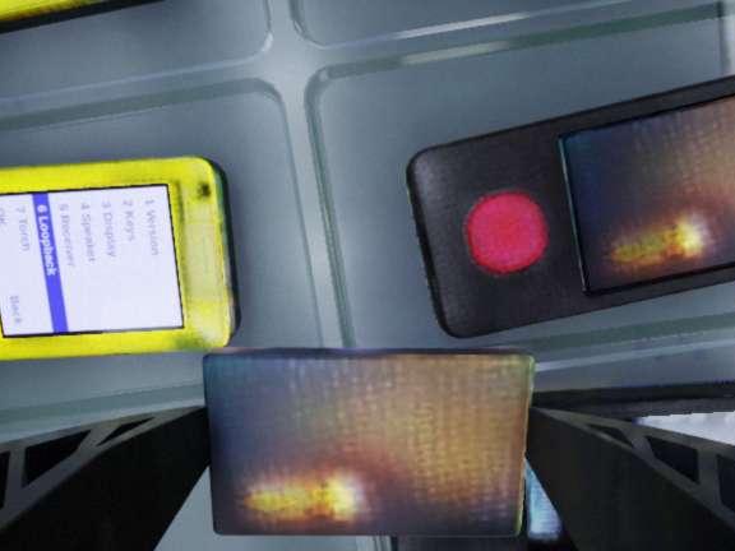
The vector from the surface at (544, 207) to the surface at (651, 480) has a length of 8.5 centimeters.
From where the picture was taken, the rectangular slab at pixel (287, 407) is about 11.0 centimeters away.
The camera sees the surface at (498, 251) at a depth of 14.3 centimeters.
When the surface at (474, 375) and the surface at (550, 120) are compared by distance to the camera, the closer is the surface at (474, 375).
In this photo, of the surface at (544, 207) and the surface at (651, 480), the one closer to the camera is the surface at (651, 480).
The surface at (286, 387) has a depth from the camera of 10.9 centimeters.
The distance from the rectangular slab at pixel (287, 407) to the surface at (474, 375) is 4.0 centimeters.
